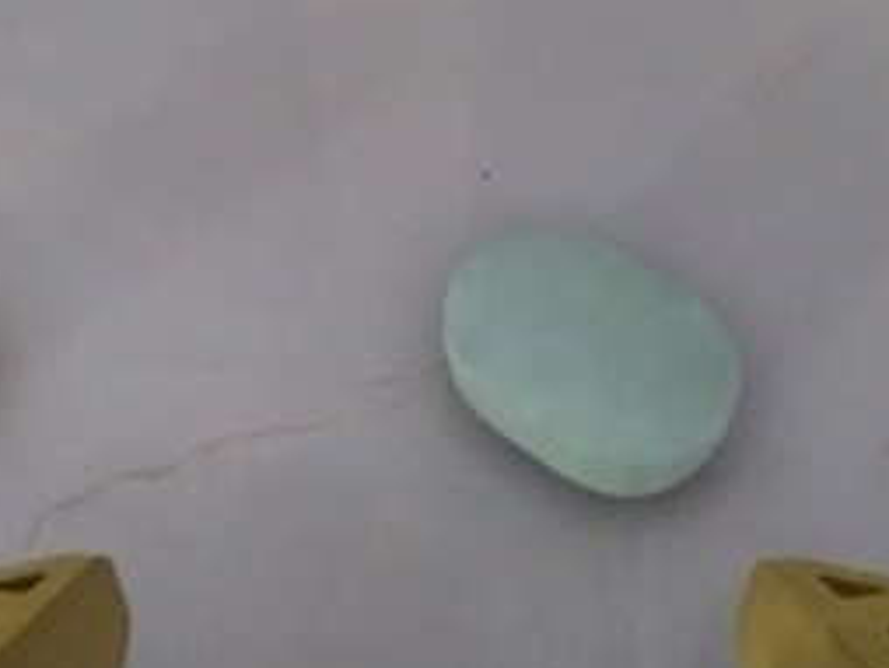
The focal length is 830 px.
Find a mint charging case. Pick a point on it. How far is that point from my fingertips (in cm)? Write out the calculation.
Where the fingertips would meet: at (432, 592), depth ≈ 9.7 cm
Mint charging case: at (526, 334), depth ≈ 15.0 cm
Ahead = object depth − fingertip depth = 15.0 − 9.7 = 5.3 cm
Right of the fingertips ≈ 1.8 cm
Down from the fingertips ≈ -3.2 cm
Total distance = √(ahead² + right² + down²) = √(5.3² + 1.8² + (-3.2)²) = 6.4 cm
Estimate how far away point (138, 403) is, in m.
0.175
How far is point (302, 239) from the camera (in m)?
0.198
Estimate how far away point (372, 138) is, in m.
0.216
